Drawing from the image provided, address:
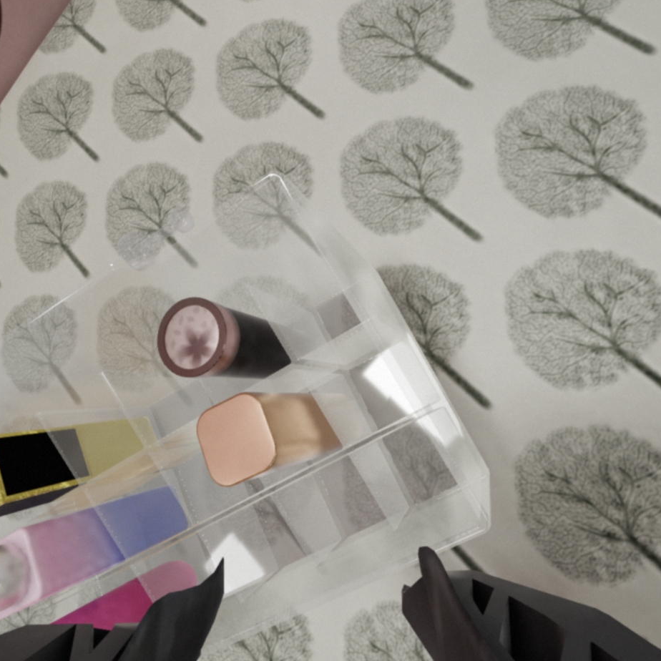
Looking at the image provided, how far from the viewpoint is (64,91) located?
25.6 cm

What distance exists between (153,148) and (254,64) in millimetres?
64

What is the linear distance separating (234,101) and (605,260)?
0.571ft

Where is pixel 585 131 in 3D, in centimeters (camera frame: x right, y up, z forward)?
(9.3, 7.3, 17.3)

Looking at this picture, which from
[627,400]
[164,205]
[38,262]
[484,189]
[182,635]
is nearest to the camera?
[182,635]

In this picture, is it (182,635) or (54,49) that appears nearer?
(182,635)

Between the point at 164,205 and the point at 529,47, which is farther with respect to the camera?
the point at 164,205

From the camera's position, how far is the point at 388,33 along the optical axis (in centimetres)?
20.2

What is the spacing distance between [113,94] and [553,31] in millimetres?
211

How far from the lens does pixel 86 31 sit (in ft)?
0.843

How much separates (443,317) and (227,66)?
161 millimetres

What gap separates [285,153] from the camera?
0.211 metres

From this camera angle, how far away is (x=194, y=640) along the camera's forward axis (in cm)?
7.6

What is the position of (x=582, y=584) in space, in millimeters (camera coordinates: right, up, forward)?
(82, -82, 158)

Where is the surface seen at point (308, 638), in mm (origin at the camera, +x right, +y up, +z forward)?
(-8, -117, 184)

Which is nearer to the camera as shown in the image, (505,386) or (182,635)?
(182,635)

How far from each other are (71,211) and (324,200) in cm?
14.1

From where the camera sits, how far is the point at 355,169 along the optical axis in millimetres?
199

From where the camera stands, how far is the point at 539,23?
0.597 feet

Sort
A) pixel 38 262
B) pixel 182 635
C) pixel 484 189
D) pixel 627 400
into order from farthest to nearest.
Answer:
pixel 38 262, pixel 484 189, pixel 627 400, pixel 182 635

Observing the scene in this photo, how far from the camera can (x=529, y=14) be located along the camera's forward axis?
0.184 metres

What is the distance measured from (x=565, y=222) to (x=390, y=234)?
6.4 cm

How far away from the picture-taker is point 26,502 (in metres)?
0.152
